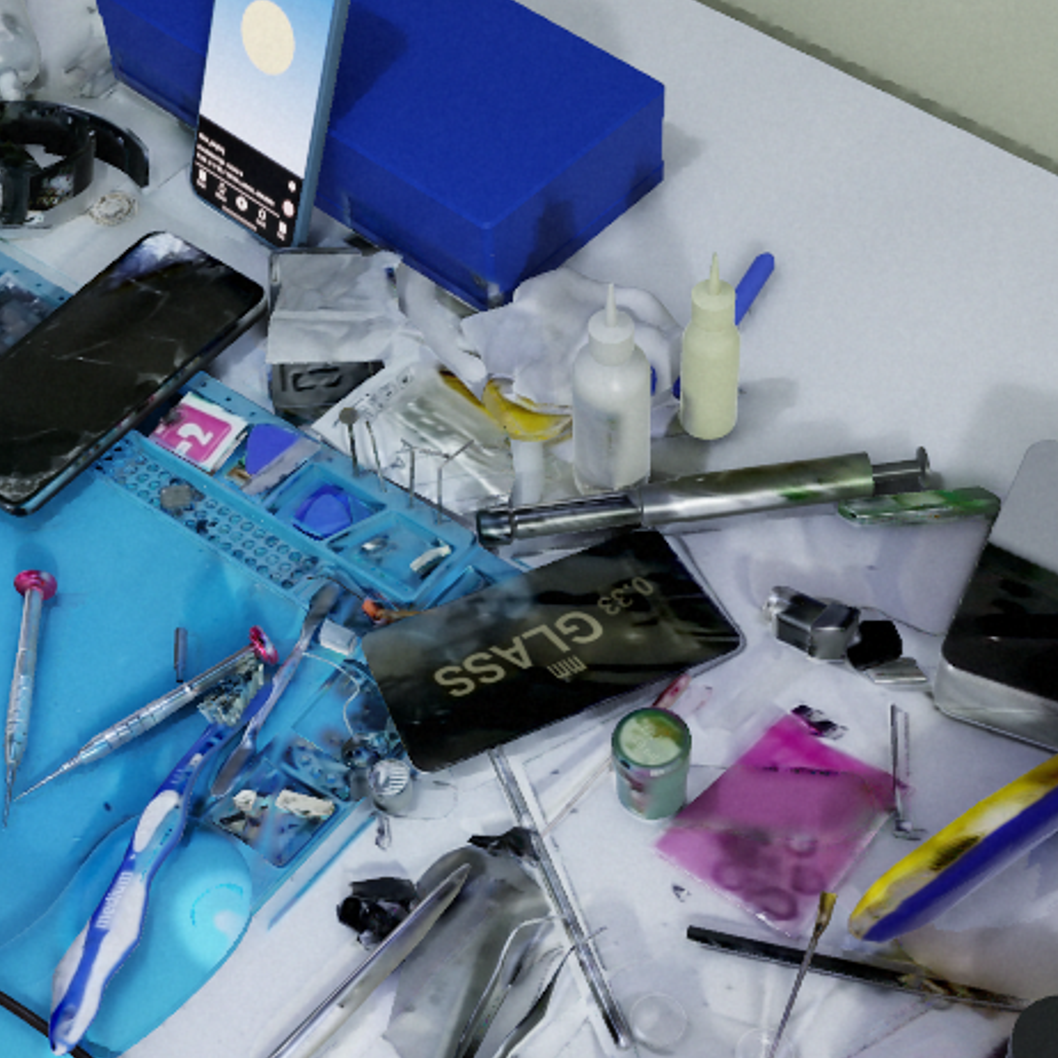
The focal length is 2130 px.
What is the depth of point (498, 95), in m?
1.022
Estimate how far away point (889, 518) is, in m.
0.940
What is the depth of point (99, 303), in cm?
99.7
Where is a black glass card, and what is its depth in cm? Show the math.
Location: (646, 626)
Endpoints: (387, 708), (698, 582)
Size in the image = sqrt((698 - 387)**2 + (708 - 582)**2) = 336 px
Physical size ~ 14.7 cm
Distance from the camera = focal length * physical size / size in the image = 2130 * 14.7 / 336 = 93.2 cm
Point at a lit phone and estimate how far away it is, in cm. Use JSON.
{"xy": [305, 10], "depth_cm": 97.6}
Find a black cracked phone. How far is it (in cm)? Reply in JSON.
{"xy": [19, 454], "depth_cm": 94.4}
